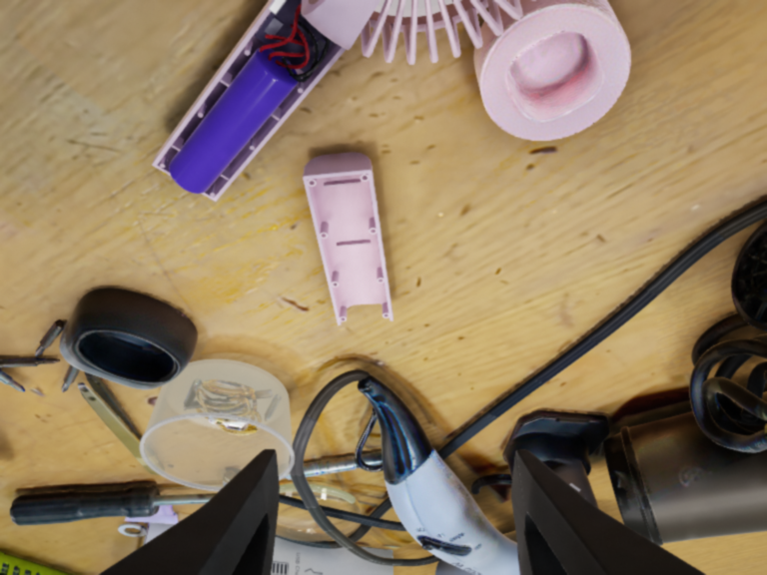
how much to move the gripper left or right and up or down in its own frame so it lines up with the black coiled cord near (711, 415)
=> 0.142 metres to the right, 0.072 metres down
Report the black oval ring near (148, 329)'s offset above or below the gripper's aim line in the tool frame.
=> 0.026 metres down
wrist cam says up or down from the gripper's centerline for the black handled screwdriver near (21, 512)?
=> down
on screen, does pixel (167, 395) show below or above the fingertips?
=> above
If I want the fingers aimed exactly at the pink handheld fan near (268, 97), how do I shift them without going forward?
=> 0.035 metres to the left, 0.074 metres up
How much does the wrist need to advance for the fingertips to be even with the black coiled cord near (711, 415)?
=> 0.117 metres
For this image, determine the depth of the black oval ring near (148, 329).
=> 0.271 metres
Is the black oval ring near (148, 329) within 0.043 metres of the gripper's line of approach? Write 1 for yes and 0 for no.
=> 0
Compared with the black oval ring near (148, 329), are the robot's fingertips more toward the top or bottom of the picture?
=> bottom
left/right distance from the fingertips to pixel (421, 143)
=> 0.010 metres to the right
